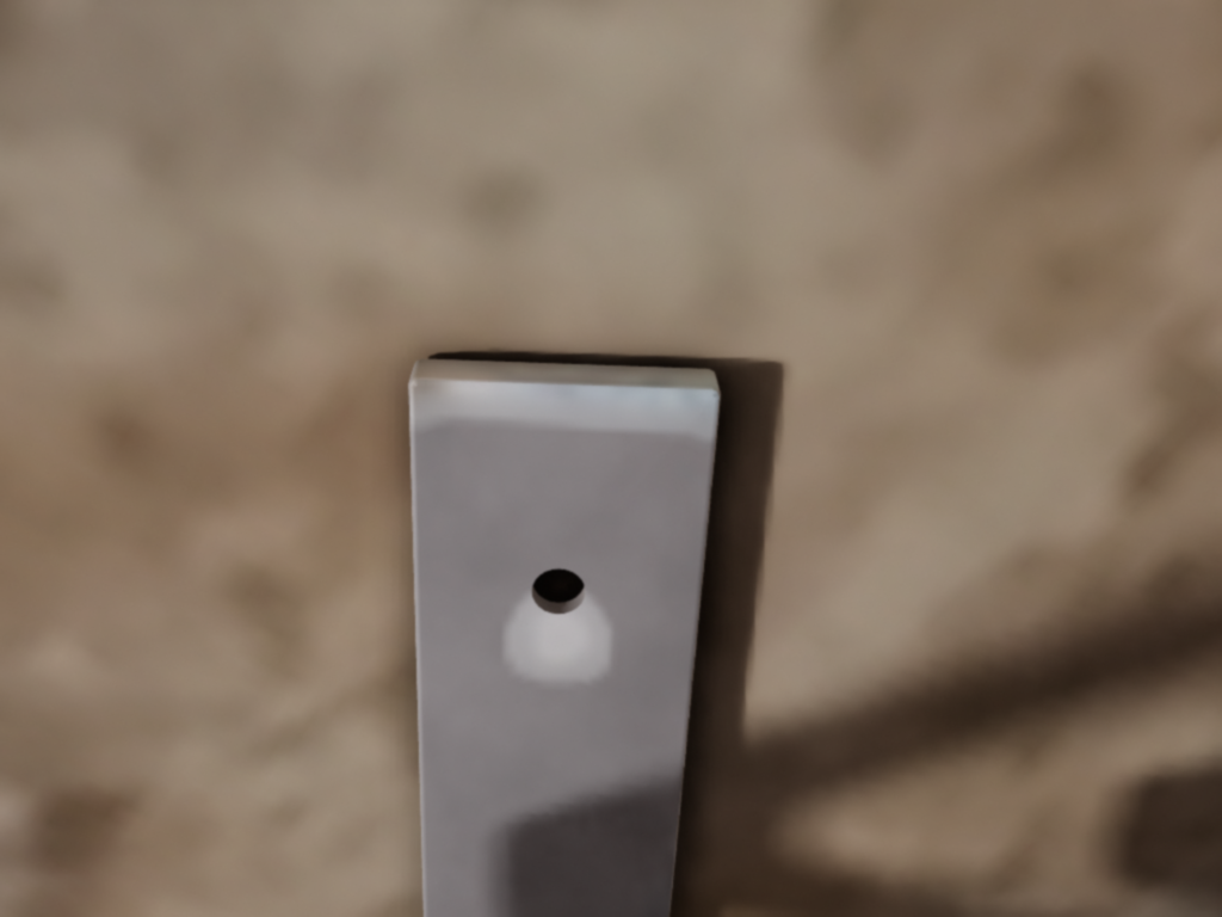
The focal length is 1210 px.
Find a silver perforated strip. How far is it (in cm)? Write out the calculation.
Pixel: (520, 810)
Endpoints: (415, 637), (696, 637)
Size in pixels = 696 − 415 = 281 px
True size ≈ 2.2 cm
Distance from the camera = focal length × true size ÷ size in pixels = 1210 × 2.2 ÷ 281 = 9.5 cm
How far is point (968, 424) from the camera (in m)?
0.09
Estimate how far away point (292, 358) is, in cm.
9.0
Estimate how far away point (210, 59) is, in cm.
8.0
